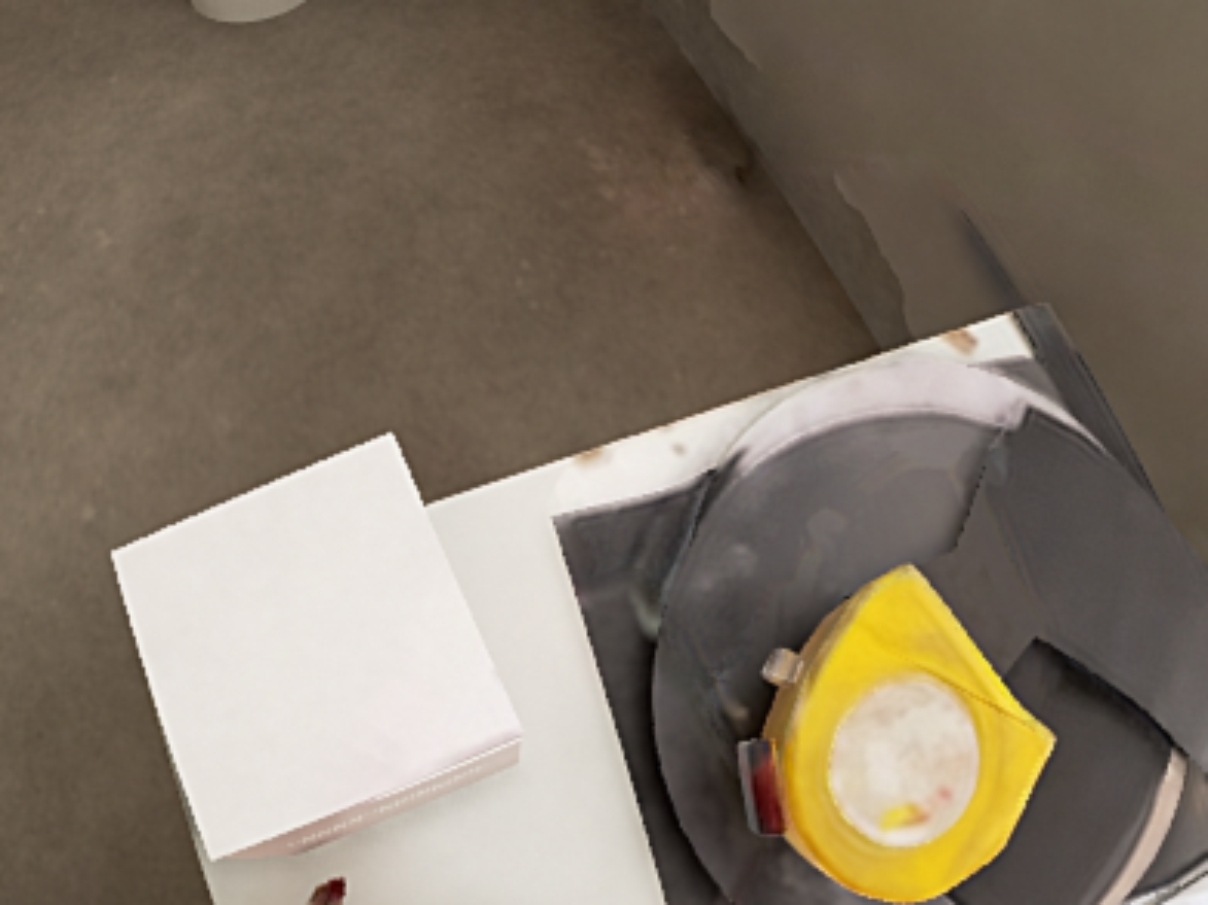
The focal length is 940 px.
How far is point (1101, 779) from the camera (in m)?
0.289
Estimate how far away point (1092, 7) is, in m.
0.661
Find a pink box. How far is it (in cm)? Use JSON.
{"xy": [341, 597], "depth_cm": 23.4}
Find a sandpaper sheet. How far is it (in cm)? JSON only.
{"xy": [1095, 594], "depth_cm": 30.7}
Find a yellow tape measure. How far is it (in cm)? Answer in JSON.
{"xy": [848, 773], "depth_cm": 25.5}
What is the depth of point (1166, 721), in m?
0.287
